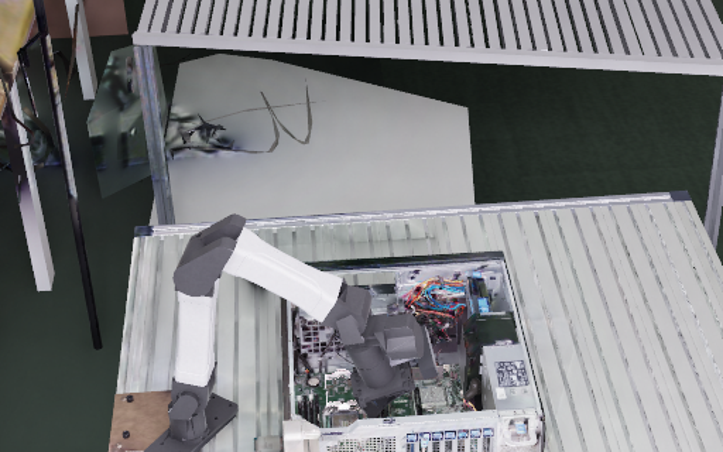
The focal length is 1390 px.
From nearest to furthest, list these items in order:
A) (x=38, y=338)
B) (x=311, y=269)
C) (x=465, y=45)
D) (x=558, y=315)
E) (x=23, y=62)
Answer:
(x=311, y=269)
(x=558, y=315)
(x=23, y=62)
(x=465, y=45)
(x=38, y=338)

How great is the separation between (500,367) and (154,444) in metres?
0.612

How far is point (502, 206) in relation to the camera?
3011 mm

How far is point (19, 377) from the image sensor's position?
12.704 ft

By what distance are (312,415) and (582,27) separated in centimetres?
167.3

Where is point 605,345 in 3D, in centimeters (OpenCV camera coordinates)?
(45.8, 22.5, 261.9)

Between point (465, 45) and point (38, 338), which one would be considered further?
point (38, 338)

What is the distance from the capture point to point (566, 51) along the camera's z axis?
3.608 meters

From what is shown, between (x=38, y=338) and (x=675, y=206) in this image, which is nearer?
(x=675, y=206)

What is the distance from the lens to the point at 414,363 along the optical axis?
257.6 centimetres

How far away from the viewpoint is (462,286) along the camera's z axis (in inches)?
101.84

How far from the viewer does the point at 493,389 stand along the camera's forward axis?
2277 millimetres

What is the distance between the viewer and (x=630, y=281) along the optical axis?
2777 millimetres

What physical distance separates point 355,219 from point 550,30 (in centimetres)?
101.4

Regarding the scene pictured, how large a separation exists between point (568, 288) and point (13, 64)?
1.782m

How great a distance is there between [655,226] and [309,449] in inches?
41.52

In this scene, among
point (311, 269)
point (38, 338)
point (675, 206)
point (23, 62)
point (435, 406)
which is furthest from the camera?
point (38, 338)

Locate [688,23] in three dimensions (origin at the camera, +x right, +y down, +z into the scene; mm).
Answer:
(871, -540, 3706)

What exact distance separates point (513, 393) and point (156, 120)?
190.7 centimetres

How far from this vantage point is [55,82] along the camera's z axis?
350.1cm

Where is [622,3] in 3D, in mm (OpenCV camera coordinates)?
(714, -610, 3815)

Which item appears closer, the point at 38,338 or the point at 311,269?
the point at 311,269

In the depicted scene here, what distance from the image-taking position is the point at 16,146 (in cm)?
388.5
